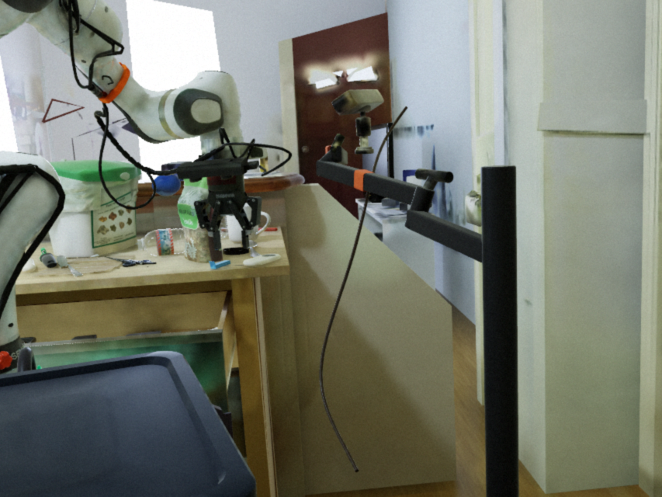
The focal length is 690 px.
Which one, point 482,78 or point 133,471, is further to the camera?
point 482,78

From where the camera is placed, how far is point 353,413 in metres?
2.24

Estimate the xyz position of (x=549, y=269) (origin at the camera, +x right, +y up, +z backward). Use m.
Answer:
(0.658, -0.064, -2.064)

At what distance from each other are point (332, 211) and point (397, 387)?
0.61 meters

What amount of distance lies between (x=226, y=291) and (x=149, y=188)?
19.76 inches

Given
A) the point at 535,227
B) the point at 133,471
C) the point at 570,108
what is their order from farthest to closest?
the point at 535,227 > the point at 570,108 > the point at 133,471

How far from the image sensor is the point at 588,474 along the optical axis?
2184 millimetres

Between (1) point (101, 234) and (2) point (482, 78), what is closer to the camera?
(1) point (101, 234)

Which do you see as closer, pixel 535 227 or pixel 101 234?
pixel 101 234

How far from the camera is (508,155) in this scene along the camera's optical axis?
7.567ft

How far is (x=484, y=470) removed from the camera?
92.65 inches

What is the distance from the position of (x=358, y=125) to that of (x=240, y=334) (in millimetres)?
523

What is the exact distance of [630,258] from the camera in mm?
2080

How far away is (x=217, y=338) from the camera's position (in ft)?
3.67

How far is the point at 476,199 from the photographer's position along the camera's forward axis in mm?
2564

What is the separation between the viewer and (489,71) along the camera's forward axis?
8.351 ft

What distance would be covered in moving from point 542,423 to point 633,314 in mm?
442

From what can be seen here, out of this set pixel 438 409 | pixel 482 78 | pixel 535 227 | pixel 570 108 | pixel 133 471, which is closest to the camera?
pixel 133 471

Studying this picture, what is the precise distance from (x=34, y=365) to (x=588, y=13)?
174.8 cm

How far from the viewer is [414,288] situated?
7.171 ft

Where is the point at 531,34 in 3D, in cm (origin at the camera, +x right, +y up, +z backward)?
(59.4, 63.4, -203.6)

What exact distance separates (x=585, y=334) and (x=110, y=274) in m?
1.42

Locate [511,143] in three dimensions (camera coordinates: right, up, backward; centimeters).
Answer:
(59.7, 34.7, -226.8)
